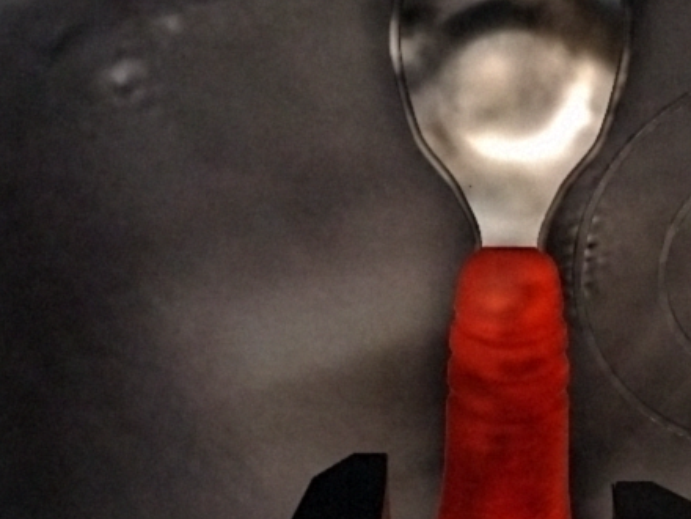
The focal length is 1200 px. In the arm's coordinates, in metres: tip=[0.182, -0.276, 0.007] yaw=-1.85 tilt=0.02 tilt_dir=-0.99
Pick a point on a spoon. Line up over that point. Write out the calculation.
Spoon: at (517, 69)
Spot straight below the gripper: (505, 482)
Offset right in the picture ≈ 0.002 m
Offset up in the picture ≈ 0.059 m
Picture right, in the arm's axes = (cos(yaw), sin(yaw)) = (cos(-1.85), sin(-1.85)) = (-0.276, -0.961)
Picture up, in the arm's axes = (-sin(yaw), cos(yaw)) = (0.961, -0.276)
Move = offset right × picture right + offset up × picture up = 0.002 × (-0.276, -0.961) + 0.059 × (0.961, -0.276) = (0.056, -0.018) m
New position = tip + move = (0.182, -0.276) + (0.056, -0.018) = (0.238, -0.294) m
Distance to move = √(0.056² + (-0.018)²) = 0.059 m
Lined up before the move (within 0.02 m)? 0.059 ≥ 0.02, so no
